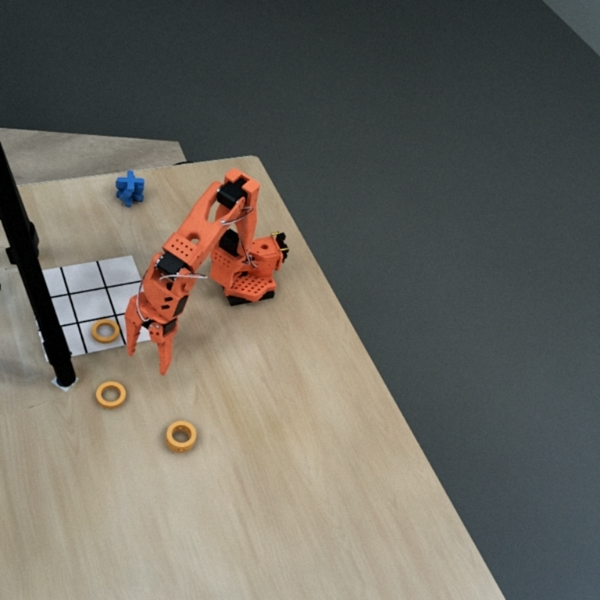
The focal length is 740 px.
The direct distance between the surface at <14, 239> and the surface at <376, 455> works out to 2.0 feet.
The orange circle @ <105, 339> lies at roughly 3.8 feet from the camera.
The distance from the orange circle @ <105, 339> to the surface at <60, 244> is 0.7 feet.
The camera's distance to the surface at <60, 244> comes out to 4.1 feet.
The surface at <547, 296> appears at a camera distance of 8.2 feet.
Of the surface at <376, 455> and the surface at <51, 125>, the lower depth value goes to the surface at <376, 455>.
